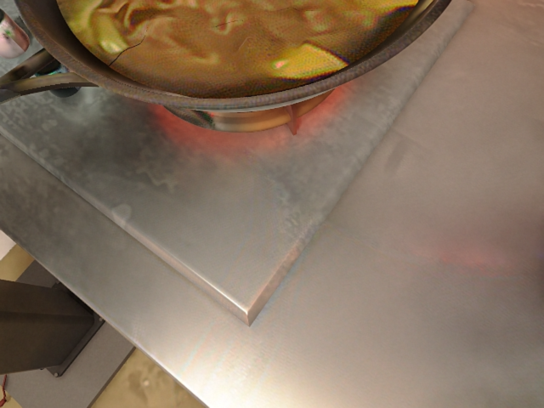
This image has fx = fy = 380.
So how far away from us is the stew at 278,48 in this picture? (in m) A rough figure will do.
0.26
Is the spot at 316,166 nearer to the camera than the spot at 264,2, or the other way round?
spot at 264,2
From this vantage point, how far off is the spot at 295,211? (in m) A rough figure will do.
0.37
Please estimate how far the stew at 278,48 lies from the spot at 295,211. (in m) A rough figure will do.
0.16
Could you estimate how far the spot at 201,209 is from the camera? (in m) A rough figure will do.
0.37
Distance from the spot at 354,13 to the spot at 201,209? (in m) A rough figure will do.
0.22
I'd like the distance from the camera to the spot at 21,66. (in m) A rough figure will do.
0.24
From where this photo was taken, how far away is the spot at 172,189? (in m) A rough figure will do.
0.38
